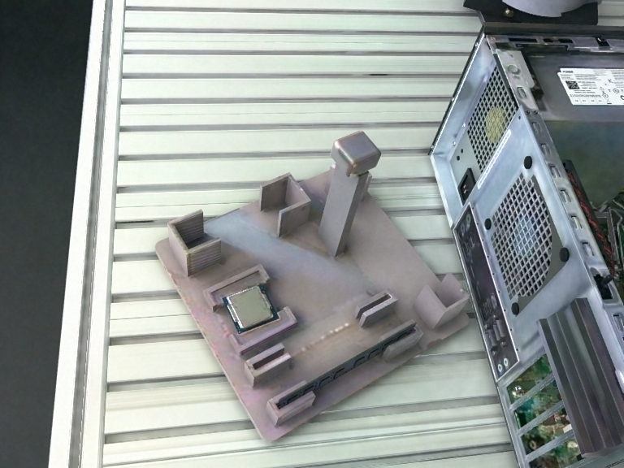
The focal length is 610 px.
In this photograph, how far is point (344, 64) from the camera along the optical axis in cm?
73.5

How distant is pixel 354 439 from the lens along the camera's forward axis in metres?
0.492

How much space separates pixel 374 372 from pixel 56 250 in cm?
114.4

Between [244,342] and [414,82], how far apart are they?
398 mm

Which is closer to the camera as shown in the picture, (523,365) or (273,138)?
(523,365)

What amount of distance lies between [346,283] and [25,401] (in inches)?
38.25

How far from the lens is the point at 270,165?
63.5cm

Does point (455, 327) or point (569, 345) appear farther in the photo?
point (455, 327)

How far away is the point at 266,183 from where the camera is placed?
56.3cm

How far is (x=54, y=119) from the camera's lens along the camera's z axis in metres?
1.664

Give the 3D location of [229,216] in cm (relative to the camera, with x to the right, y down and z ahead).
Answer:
(-7.9, -1.7, 58.5)

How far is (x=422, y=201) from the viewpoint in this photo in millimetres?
632

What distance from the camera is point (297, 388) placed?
466 millimetres

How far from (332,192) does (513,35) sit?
0.700 feet

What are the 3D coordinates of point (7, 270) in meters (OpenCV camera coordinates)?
(-0.702, 0.083, 1.402)

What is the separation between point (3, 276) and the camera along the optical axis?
4.566ft

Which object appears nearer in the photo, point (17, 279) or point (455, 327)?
point (455, 327)

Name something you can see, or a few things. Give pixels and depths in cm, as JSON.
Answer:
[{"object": "silver processor chip", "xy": [251, 312], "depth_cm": 51.6}, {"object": "parts holder", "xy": [316, 288], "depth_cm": 55.2}]
